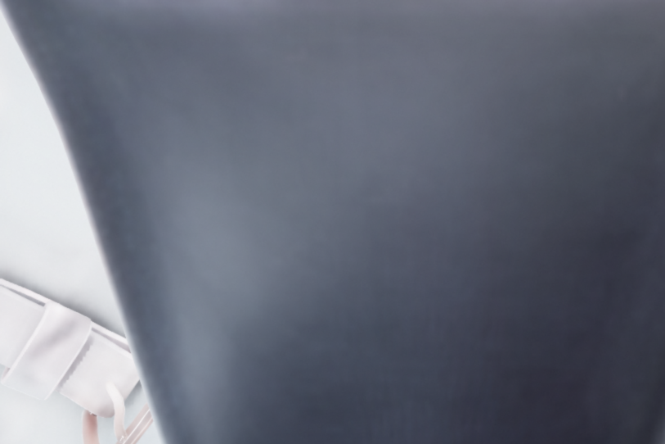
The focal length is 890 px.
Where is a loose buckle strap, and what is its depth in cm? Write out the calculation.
Pixel: (48, 337)
Edges: (35, 398), (102, 327)
Size in the image = √((102 − 35)² + (398 − 327)²) = 98 px
Physical size ≈ 2.2 cm
Distance from the camera = focal length × physical size ÷ size in the image = 890 × 2.2 ÷ 98 = 20.0 cm
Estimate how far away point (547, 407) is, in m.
0.061
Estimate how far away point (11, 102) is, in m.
0.185
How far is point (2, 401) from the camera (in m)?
0.220
